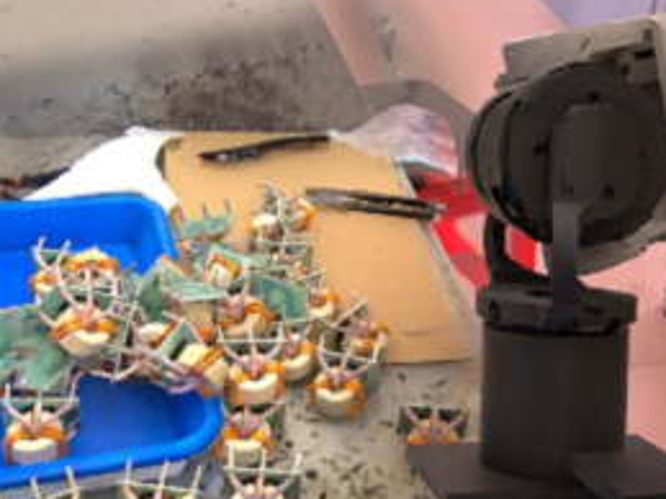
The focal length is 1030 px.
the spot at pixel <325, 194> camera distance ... 76.8 cm
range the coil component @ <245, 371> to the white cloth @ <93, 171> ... 26.2 cm
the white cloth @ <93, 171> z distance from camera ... 74.7 cm
